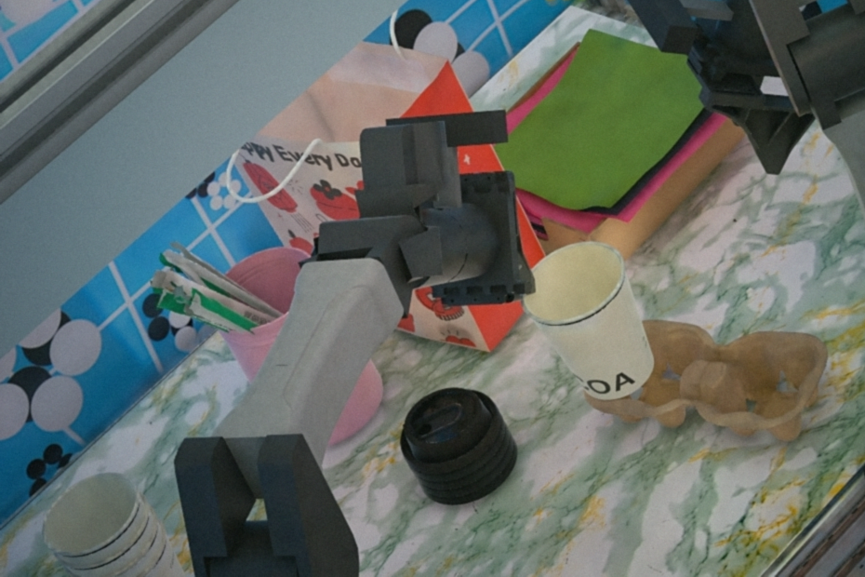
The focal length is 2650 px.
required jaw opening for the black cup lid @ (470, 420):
0.3 ft.
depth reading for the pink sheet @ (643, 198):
7.8 ft.
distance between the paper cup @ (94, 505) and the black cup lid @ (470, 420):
1.1 ft.
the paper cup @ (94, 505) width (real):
0.3 ft.
